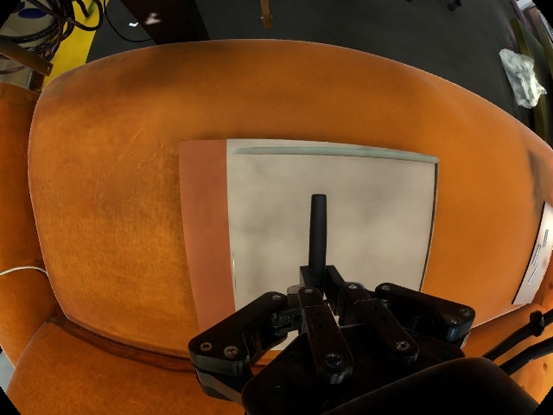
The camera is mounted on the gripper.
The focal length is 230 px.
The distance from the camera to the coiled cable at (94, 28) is 154 mm.
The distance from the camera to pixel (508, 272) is 327 mm.
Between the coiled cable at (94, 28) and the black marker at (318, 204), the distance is 340 mm.
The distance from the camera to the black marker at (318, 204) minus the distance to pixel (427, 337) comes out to 77 mm.
